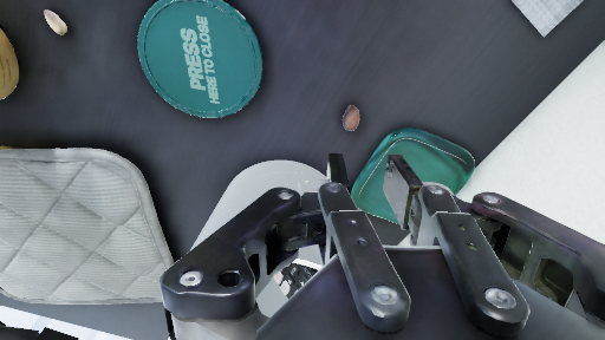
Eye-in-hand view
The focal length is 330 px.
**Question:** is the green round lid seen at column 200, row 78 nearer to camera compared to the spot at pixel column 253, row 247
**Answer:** Nope

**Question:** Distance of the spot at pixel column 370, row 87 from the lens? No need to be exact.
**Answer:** Looks like 10 inches.

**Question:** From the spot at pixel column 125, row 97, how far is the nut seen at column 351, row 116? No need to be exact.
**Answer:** Just about 7 inches.

